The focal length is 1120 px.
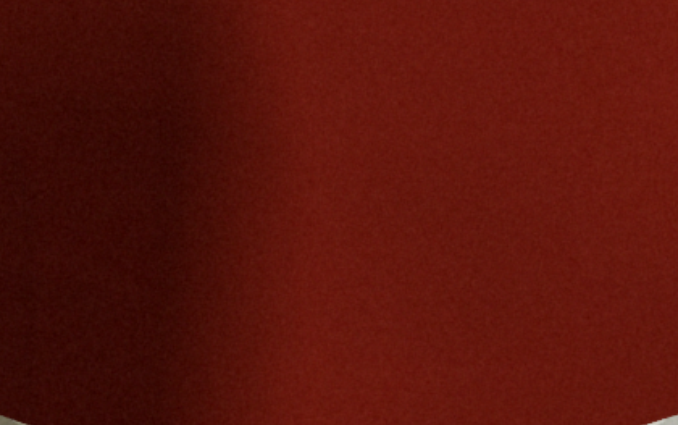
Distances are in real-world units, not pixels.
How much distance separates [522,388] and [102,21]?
1.04 inches

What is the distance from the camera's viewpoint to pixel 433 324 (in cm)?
5.4

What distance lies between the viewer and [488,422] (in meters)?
0.056

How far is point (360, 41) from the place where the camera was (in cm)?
5.1

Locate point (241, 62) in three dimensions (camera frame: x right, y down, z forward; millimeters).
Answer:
(-4, -7, 52)

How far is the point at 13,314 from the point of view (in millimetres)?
55

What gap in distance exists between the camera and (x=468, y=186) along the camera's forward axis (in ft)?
0.173

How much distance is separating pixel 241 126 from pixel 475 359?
1.6 cm

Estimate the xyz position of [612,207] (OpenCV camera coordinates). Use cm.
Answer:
(1.3, 0.0, 5.3)

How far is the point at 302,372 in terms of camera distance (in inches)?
2.17

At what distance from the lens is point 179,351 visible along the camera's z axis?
2.16 inches

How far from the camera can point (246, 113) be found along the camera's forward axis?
5.2cm

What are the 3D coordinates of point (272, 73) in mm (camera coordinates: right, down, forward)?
(-3, -6, 52)

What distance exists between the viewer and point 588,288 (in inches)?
2.12
